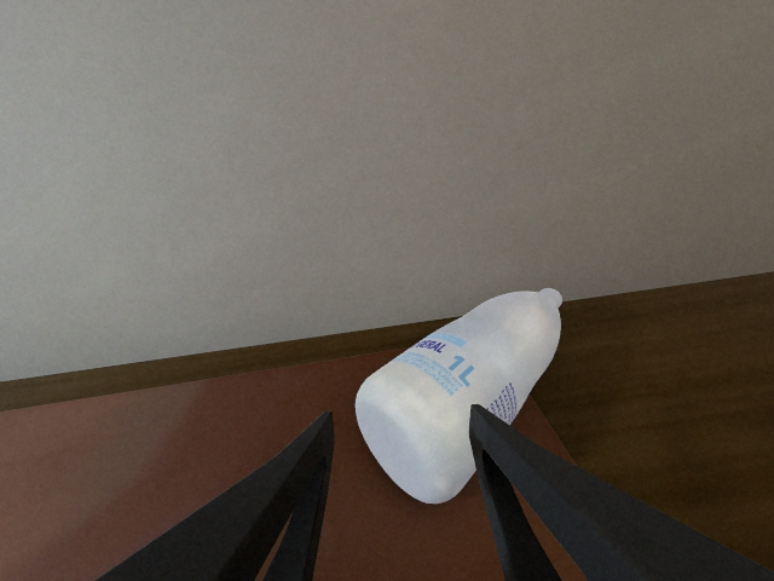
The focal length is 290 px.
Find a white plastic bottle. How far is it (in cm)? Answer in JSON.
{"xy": [508, 360], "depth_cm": 19.2}
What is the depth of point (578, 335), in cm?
31.1
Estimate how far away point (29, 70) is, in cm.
23.8
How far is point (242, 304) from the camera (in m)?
0.360
